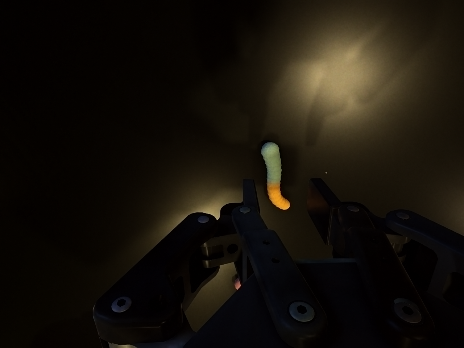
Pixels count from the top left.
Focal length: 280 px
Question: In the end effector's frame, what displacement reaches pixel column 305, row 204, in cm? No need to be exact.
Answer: 3 cm right, 3 cm down and 4 cm forward from the fingertips.

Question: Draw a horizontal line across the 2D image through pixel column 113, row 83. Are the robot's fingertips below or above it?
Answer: In the 2D image, the robot's fingertips are below pixel column 113, row 83.

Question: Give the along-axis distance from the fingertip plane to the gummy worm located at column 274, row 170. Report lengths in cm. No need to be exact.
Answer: I'd say 3 cm.

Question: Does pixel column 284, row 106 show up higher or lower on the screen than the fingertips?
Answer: In the image, pixel column 284, row 106 appears higher than the fingertips.

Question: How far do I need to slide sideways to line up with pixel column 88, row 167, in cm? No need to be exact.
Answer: Roughly 14 cm left for pixel column 88, row 167.

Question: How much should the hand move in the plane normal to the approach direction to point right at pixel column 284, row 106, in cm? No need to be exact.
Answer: It needs 1 cm right and 5 cm up.

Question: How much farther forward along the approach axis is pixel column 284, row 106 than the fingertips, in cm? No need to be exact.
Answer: About 4 cm.

